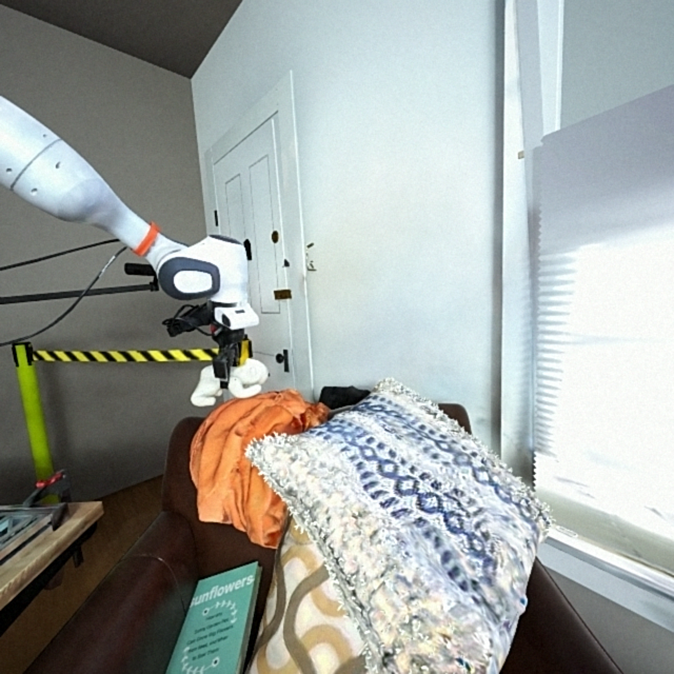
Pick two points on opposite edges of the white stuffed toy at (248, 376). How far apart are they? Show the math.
Actual size ≈ 9.7 cm
Edge pixels: (245, 398), (251, 359)
Size in pixels = √((251 - 245)² + (398 - 359)²) = 39 px
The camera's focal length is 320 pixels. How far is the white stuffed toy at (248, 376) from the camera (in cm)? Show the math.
Distance = focal length · actual size / size in pixels = 320 · 9.7 / 39 = 79.6 cm
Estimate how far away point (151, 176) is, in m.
2.116
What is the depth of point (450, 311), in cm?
104.9
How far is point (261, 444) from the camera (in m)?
0.587
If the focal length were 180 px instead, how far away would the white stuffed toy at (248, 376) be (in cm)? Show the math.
Distance = focal length · actual size / size in pixels = 180 · 9.7 / 39 = 44.8 cm
